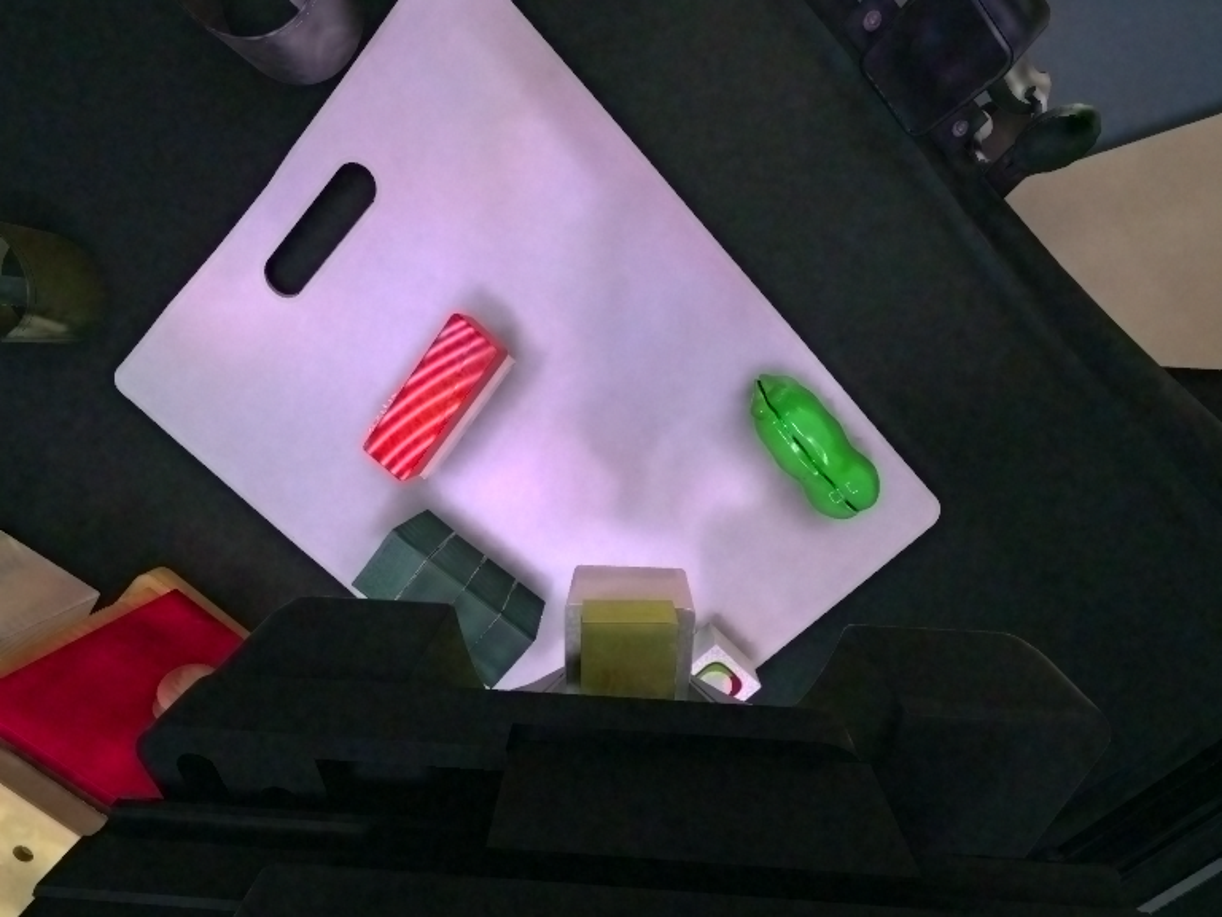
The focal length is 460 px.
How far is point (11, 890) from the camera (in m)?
0.180
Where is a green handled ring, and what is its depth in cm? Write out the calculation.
Location: (77, 303)
Opposite edges: (53, 234), (53, 342)
Size in pixels = 342 - 234 = 108 px
Actual size ≈ 5.3 cm
Distance from the camera = focal length · actual size / size in pixels = 460 · 5.3 / 108 = 22.6 cm
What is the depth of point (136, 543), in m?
0.269
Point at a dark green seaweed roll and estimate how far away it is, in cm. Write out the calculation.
Location: (389, 559)
Opposite edges: (383, 540), (418, 571)
Size in pixels = √((418 - 383)² + (571 - 540)²) = 47 px
Actual size ≈ 2.2 cm
Distance from the camera = focal length · actual size / size in pixels = 460 · 2.2 / 47 = 21.5 cm
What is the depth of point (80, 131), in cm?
22.3
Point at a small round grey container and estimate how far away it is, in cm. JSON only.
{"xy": [326, 40], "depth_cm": 19.9}
